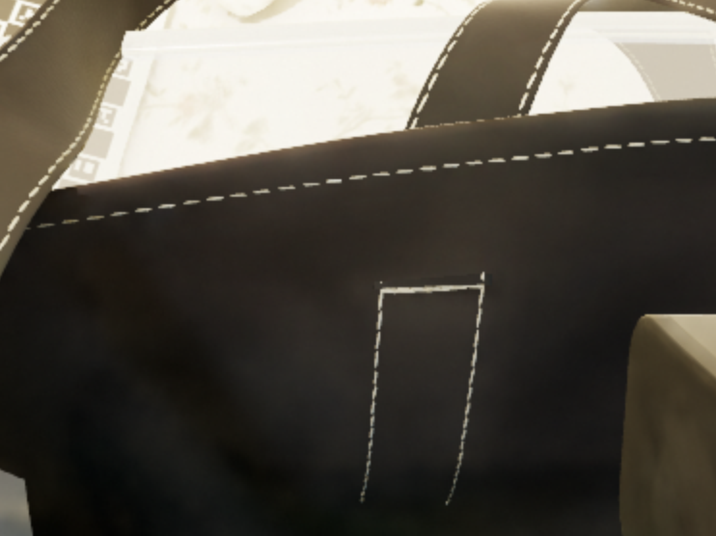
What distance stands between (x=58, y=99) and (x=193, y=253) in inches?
1.78

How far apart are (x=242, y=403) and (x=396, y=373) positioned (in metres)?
0.04

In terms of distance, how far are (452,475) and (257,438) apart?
5.5 cm

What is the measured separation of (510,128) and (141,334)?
10.0cm

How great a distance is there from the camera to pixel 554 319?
25.6 cm

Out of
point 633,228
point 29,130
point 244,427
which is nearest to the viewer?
point 29,130

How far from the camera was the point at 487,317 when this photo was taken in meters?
0.25

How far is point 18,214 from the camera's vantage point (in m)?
0.20

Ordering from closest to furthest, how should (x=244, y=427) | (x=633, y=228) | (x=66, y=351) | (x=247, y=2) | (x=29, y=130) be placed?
(x=29, y=130) → (x=633, y=228) → (x=66, y=351) → (x=244, y=427) → (x=247, y=2)

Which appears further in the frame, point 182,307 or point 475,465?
point 475,465

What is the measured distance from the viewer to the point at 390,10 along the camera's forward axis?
2.238 feet

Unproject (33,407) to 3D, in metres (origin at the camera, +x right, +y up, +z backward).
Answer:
(-0.086, -0.037, -0.286)

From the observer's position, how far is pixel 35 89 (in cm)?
23.2

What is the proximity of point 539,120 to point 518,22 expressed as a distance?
55 millimetres

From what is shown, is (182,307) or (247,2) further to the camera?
(247,2)

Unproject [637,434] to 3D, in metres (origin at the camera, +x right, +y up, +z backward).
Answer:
(0.024, -0.014, -0.094)

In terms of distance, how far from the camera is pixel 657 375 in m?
0.09

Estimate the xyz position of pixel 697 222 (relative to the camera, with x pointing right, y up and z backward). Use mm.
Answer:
(75, 10, -245)

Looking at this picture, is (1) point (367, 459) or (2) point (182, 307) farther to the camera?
(1) point (367, 459)

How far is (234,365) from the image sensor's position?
10.52 inches

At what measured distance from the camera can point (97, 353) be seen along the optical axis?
0.877ft

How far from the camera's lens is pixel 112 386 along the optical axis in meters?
0.28

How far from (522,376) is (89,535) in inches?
6.72
